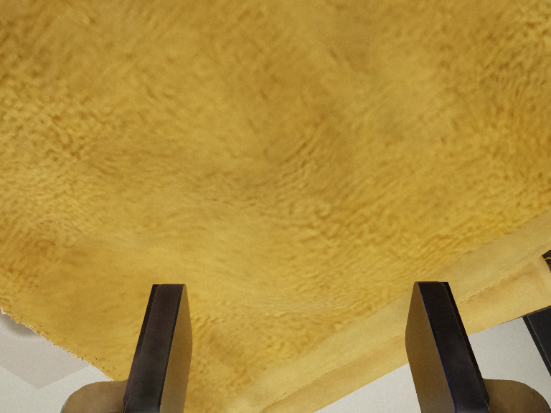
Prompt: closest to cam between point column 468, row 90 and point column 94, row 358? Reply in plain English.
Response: Of point column 94, row 358 and point column 468, row 90, the one nearer the lens is point column 468, row 90.

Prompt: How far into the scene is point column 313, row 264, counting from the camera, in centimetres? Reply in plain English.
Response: The camera is separated from point column 313, row 264 by 16.5 cm.

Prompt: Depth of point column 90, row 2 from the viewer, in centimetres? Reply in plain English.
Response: The distance from the camera to point column 90, row 2 is 12.1 cm.

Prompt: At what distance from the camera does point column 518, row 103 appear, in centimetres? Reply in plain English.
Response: The distance between the lens and point column 518, row 103 is 14.9 cm.

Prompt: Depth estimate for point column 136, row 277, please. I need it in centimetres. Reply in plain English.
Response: The estimated depth of point column 136, row 277 from the camera is 18.1 cm.

